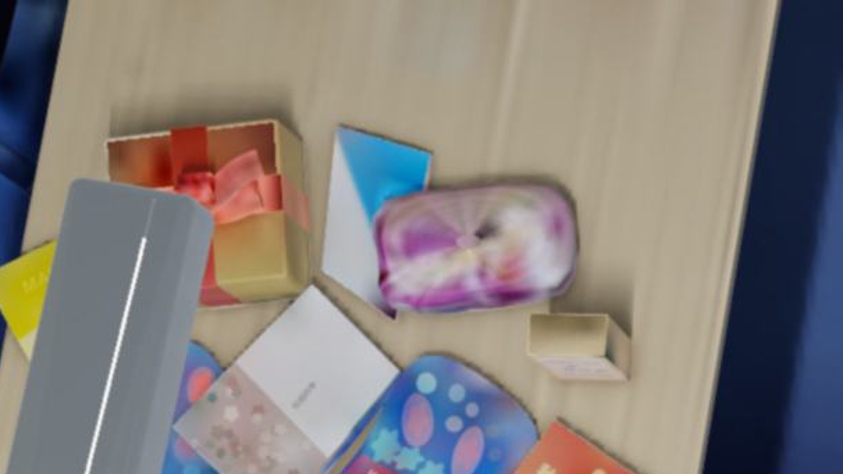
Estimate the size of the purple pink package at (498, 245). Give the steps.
Physical span ≈ 21.8 cm
Edges: (378, 258), (575, 237)
Span in pixels = √((575 − 378)² + (258 − 237)²) = 198 px
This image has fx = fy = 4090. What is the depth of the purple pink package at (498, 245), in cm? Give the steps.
Distance from the camera = focal length × physical span ÷ span in pixels = 4090 × 21.8 ÷ 198 = 450.3 cm
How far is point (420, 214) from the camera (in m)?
4.466
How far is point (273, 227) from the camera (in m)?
4.442
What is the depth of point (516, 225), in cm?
444.4
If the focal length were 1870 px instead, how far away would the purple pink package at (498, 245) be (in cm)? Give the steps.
Distance from the camera = focal length × physical span ÷ span in pixels = 1870 × 21.8 ÷ 198 = 205.9 cm
